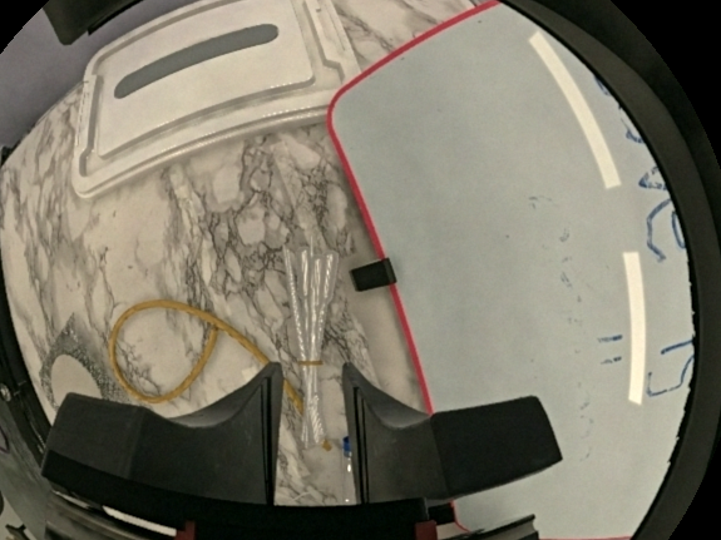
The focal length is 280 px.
<question>Determine the axial distance between the fingertips and the white plastic bin lid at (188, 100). Report lengths in inches. Leave out the unit.</question>
<answer>7</answer>
<question>Is the white plastic bin lid further left than the gripper is? Reply YES or NO.</question>
<answer>YES</answer>
<question>Along the gripper's forward direction, how far do the fingertips have left to the surface at (485, 70) in inches? Leave out the unit.</question>
<answer>3</answer>
<question>Need depth of the yellow rubber tube seen at (187, 308) from the camera. Report lengths in inches. Leave out the unit.</question>
<answer>8</answer>
<question>What is the projected distance from the fingertips to the surface at (322, 72) along the approach direction in inches? Leave out the unit.</question>
<answer>7</answer>
<question>how far ahead along the gripper direction is the surface at (253, 331)
Report lengths in inches. Leave out the unit.</question>
<answer>2</answer>
